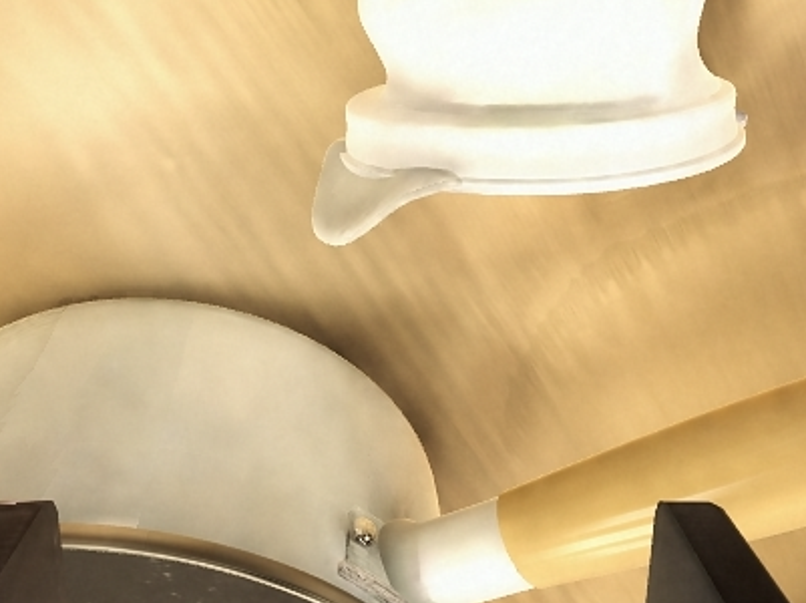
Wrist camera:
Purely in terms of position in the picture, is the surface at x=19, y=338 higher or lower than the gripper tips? higher
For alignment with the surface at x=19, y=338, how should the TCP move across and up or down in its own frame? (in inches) left: 3.4, then down: 0.6
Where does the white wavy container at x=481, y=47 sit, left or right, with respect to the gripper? right
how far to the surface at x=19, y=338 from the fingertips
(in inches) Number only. 5.5
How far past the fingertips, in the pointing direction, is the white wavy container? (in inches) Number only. 1.7
